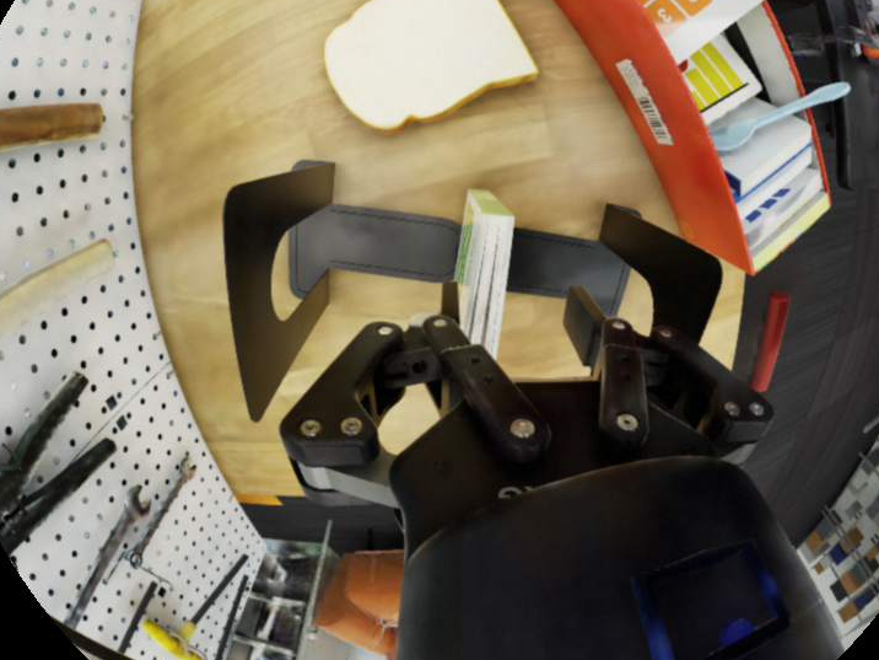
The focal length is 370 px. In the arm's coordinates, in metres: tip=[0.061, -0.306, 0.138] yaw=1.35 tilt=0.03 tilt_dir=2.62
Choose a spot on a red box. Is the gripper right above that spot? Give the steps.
Red box: at (626, 53)
Going straight down, the gripper lands at: (491, 241)
Error right in the image ≈ 0.075 m
Error up in the image ≈ 0.143 m
Image right, in the arm's axes = (cos(yaw), sin(yaw)) = (cos(1.35), sin(1.35)) = (0.219, 0.976)
Image up, in the arm's axes = (-sin(yaw), cos(yaw)) = (-0.976, 0.219)
Move = error right · image right + error up · image up = 0.075 · (0.219, 0.976) + 0.143 · (-0.976, 0.219) = (-0.123, 0.105) m
New position = tip + move = (0.061, -0.306) + (-0.123, 0.105) = (-0.062, -0.201) m
Length of the move = √((-0.123)² + 0.105²) = 0.162 m
Lined up (within 0.02 m)? 0.162 ≥ 0.02, so no
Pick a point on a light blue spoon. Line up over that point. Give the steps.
Light blue spoon: at (740, 133)
Going straight down, the gripper lands at: (491, 241)
Error right in the image ≈ 0.155 m
Error up in the image ≈ 0.105 m
Image right, in the arm's axes = (cos(yaw), sin(yaw)) = (cos(1.35), sin(1.35)) = (0.219, 0.976)
Image up, in the arm's axes = (-sin(yaw), cos(yaw)) = (-0.976, 0.219)
Move = error right · image right + error up · image up = 0.155 · (0.219, 0.976) + 0.105 · (-0.976, 0.219) = (-0.069, 0.174) m
New position = tip + move = (0.061, -0.306) + (-0.069, 0.174) = (-0.008, -0.132) m
Length of the move = √((-0.069)² + 0.174²) = 0.187 m
Lined up before moving (within 0.02 m)? 0.187 ≥ 0.02, so no
